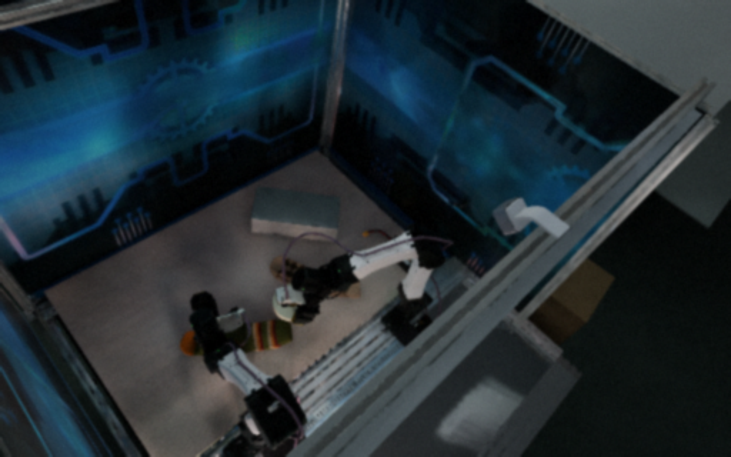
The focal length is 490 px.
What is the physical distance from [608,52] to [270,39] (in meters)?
0.95

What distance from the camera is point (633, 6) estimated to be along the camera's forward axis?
194.6 cm

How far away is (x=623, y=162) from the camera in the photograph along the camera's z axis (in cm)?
79.2

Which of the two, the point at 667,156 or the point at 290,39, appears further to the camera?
the point at 290,39

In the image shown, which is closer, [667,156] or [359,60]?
[667,156]

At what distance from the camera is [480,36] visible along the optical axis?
131.4 centimetres

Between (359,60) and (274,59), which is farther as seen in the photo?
(359,60)

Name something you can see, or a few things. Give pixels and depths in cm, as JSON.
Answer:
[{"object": "grey compartment box", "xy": [286, 220], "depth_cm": 171.9}]

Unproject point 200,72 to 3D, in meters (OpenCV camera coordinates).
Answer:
(-0.470, -0.446, 1.394)

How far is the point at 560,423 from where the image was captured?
233.4 cm

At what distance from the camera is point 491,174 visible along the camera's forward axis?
152.6 cm

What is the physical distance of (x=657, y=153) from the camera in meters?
0.86

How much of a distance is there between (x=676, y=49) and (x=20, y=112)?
7.207 ft

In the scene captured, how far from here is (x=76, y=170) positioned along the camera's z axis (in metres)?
1.32

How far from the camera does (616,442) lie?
2327 mm

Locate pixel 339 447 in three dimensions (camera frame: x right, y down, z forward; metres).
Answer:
(-0.025, 0.203, 0.454)

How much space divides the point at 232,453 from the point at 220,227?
2.514ft

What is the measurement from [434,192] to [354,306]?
0.50 metres
